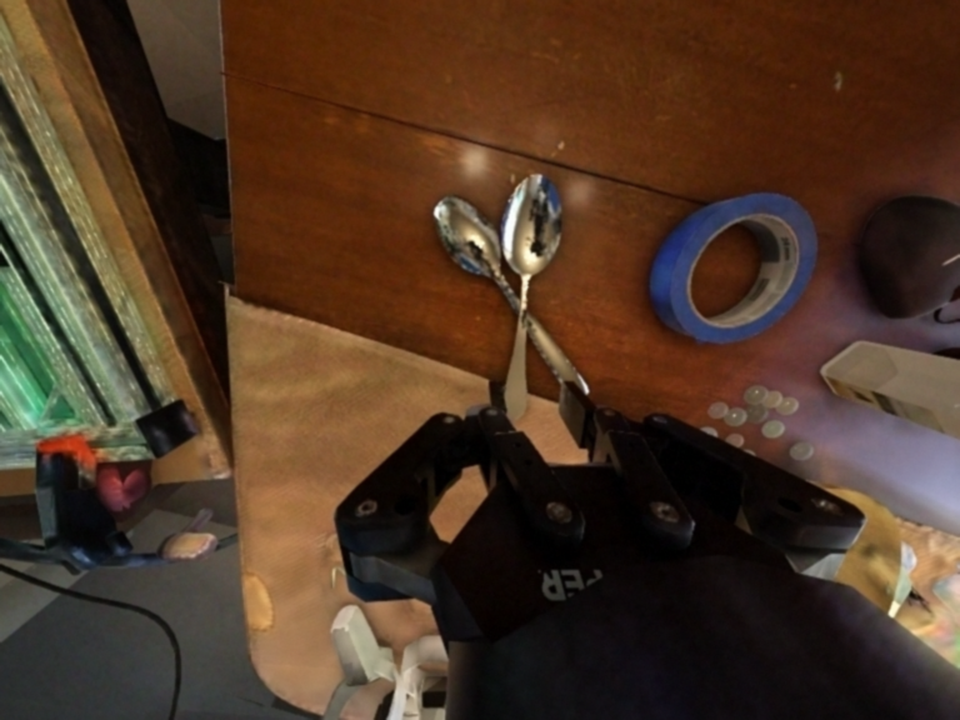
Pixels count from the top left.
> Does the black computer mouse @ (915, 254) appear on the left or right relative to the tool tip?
right
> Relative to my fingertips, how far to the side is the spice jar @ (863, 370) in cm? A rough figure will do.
right: 30 centimeters
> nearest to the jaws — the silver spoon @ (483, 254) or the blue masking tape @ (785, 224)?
the silver spoon
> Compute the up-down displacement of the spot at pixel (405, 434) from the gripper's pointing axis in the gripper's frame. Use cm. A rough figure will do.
down: 9 centimeters
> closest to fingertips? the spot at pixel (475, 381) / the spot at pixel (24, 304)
the spot at pixel (475, 381)
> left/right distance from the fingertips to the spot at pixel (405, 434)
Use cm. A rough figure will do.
left: 10 centimeters
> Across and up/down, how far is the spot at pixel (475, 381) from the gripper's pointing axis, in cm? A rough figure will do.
left: 3 centimeters / down: 3 centimeters
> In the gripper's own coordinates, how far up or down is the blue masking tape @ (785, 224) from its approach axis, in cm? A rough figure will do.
up: 10 centimeters
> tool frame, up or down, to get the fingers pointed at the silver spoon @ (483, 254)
up
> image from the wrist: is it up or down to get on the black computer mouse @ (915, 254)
up
